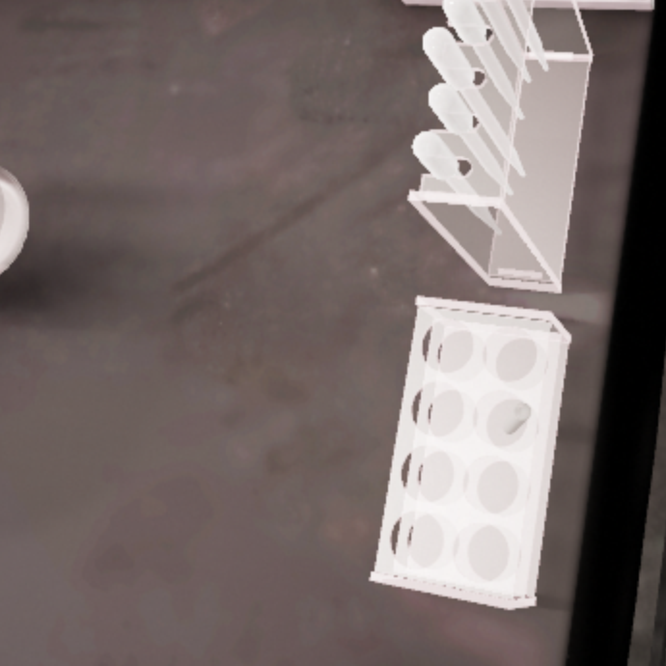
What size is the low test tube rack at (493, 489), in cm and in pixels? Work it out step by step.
True size ≈ 15.6 cm
Edges: (451, 597), (499, 306)
Size in pixels = √((499 - 451)² + (597 - 306)²) = 295 px
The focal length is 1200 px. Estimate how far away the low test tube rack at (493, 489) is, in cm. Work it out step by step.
Distance = focal length · true size / size in pixels = 1200 · 15.6 / 295 = 63.5 cm
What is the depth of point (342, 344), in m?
0.764
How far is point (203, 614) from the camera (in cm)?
74.4
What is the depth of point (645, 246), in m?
0.832
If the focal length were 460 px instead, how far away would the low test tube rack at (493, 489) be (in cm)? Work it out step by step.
Distance = focal length · true size / size in pixels = 460 · 15.6 / 295 = 24.3 cm
